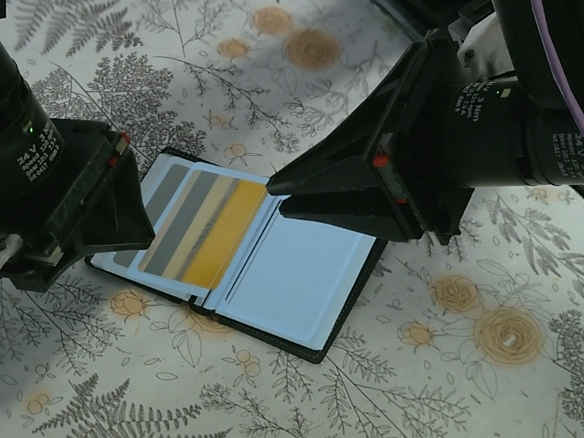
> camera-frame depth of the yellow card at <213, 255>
751 mm
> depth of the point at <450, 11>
873 mm
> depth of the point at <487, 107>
648 mm
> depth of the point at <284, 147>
823 mm
